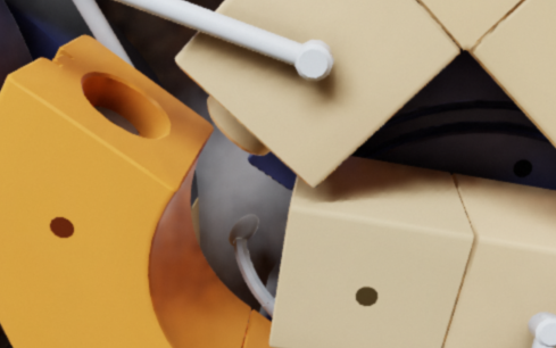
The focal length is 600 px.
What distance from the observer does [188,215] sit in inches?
5.71

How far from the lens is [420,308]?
0.381 feet

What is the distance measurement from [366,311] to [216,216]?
0.269 ft

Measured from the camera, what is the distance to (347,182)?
0.125 meters

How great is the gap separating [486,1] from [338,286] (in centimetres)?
5.8

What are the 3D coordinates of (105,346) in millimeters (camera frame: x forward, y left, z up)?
(126, 35, -36)

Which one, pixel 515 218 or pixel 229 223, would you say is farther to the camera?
pixel 229 223

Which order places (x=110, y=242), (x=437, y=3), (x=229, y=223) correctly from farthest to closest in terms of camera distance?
(x=229, y=223), (x=110, y=242), (x=437, y=3)

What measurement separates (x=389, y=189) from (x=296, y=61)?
0.040 m

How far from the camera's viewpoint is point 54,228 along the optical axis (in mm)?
115

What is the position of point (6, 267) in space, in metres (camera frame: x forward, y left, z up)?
(0.120, 0.052, -0.018)

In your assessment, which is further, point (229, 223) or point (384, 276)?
point (229, 223)

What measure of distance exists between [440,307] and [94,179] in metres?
0.069

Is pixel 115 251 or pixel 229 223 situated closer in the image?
pixel 115 251

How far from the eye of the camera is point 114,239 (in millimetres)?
115

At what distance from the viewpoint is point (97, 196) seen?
0.364ft

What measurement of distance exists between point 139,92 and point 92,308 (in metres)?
0.045

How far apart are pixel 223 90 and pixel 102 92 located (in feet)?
0.115

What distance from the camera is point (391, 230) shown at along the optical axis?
0.110m

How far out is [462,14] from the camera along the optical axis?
9.5 cm

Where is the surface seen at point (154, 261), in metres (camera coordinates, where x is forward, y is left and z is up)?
(0.119, 0.024, -0.017)

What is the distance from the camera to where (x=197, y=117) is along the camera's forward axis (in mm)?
136

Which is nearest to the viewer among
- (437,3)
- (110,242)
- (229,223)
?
(437,3)
